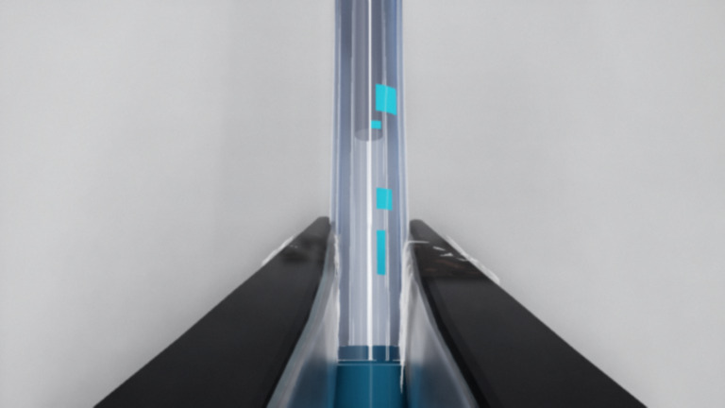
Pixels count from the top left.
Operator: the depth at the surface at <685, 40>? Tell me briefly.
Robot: The camera is 3.7in from the surface at <685, 40>.
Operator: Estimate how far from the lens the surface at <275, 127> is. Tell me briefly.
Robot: Depth: 3.4in.
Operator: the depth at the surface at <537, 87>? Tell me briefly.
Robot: Depth: 3.6in.
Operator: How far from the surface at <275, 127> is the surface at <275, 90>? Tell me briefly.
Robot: 0.3in
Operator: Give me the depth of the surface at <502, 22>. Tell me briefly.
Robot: The camera is 3.7in from the surface at <502, 22>.
